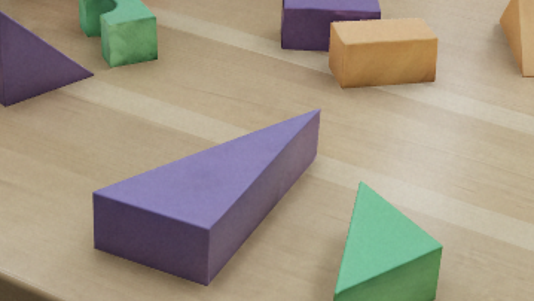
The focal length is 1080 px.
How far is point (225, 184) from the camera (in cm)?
62.4
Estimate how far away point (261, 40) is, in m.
0.882
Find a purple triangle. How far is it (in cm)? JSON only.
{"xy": [189, 207], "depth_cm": 60.1}
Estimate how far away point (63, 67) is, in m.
0.787
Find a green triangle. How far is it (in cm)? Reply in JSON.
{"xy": [387, 265], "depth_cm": 56.8}
